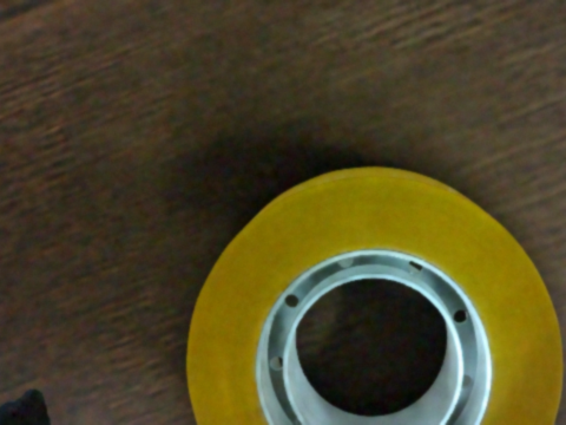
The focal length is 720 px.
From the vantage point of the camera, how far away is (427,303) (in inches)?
4.75

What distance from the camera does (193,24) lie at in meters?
0.118

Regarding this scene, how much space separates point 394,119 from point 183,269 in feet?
0.143

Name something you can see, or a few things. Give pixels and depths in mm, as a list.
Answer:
- yellow tape roll (353, 208): 100 mm

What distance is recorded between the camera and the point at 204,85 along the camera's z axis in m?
0.120

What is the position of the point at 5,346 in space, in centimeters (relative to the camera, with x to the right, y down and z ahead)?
(-4.9, 2.3, 13.0)

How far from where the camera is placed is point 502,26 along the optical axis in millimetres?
113

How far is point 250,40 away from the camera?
118mm

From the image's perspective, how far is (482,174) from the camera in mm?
117

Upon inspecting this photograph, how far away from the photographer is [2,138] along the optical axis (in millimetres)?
124

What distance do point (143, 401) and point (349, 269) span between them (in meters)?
0.048

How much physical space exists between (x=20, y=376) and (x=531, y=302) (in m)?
0.088

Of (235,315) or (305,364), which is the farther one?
(305,364)

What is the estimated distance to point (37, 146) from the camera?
0.407 feet

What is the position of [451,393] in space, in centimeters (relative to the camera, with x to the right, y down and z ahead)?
(2.5, 2.7, 10.5)

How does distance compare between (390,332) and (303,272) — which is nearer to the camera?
(303,272)

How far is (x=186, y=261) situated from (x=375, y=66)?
45 mm
